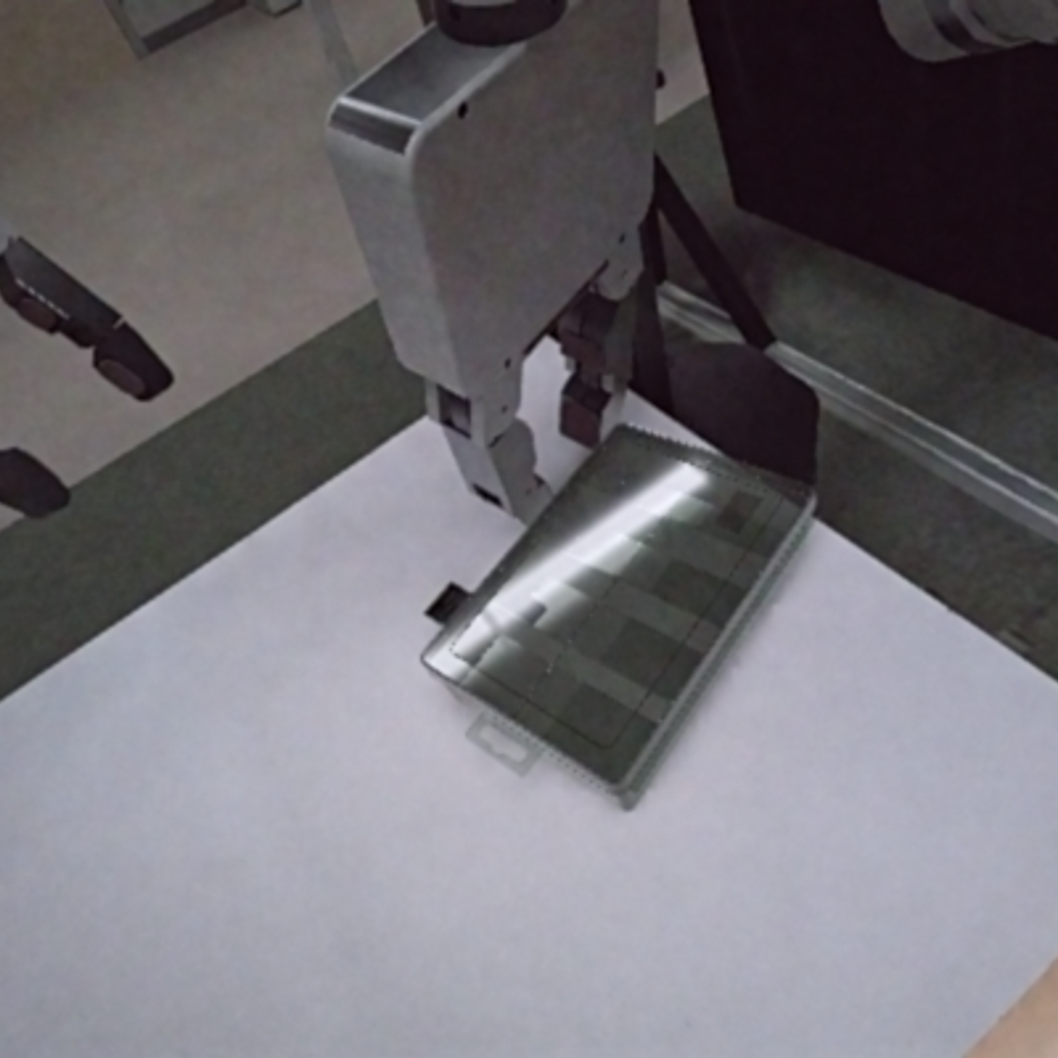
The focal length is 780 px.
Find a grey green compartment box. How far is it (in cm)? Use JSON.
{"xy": [662, 517], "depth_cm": 44.0}
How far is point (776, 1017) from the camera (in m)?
0.32
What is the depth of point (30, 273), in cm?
51.5
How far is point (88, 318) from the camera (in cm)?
53.7
